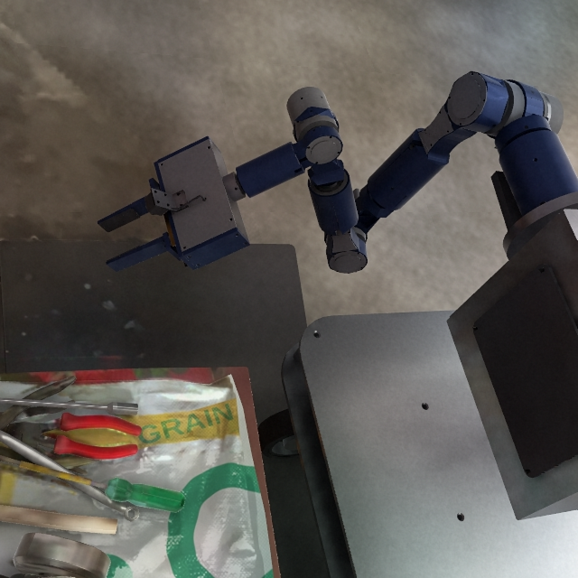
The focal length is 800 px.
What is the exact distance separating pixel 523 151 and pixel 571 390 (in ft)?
1.067

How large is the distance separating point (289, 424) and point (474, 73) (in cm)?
66.9

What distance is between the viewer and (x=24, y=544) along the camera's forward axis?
0.914 meters

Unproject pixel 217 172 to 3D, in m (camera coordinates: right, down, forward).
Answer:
(-0.092, -0.150, 1.022)

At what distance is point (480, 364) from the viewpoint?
1.038 metres

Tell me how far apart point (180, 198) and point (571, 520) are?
0.790 metres

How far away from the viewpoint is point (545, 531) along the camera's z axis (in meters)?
1.226

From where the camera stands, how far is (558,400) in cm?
90.2

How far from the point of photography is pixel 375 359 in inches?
50.41

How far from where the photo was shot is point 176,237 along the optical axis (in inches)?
39.65

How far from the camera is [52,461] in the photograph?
1.050 m

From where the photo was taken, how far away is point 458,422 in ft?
4.181

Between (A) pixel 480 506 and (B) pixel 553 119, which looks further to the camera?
(A) pixel 480 506

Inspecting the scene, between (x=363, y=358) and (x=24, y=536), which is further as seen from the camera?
(x=363, y=358)

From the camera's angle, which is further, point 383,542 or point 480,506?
point 480,506

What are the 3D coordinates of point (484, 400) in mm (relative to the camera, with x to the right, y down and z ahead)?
(253, 144, 1032)

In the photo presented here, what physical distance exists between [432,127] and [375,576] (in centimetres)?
62.4
